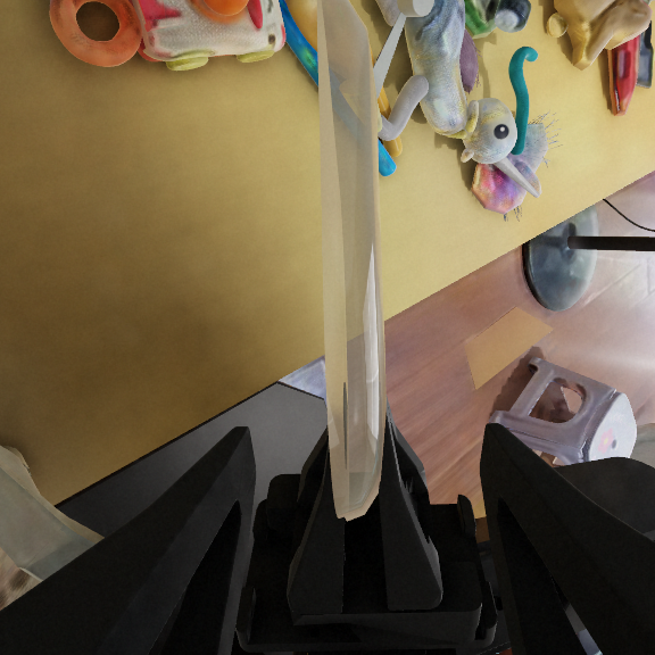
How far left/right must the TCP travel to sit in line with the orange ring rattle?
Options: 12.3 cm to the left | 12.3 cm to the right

12.3 cm to the left

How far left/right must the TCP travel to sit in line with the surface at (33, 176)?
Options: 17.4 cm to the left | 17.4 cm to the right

17.4 cm to the left

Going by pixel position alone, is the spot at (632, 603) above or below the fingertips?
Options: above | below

below

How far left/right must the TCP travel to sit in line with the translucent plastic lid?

0.3 cm to the left

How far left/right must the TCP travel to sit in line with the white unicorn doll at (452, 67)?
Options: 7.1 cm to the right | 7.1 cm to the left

7.1 cm to the right

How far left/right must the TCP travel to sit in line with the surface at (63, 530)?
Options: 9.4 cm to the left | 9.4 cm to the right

9.4 cm to the left

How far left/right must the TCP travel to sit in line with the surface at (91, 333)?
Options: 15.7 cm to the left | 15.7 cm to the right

15.7 cm to the left

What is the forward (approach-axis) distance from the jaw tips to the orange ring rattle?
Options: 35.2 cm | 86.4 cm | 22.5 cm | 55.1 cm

22.5 cm

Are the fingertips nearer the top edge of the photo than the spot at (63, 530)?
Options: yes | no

yes

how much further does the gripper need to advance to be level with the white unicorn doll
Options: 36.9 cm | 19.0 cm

36.9 cm

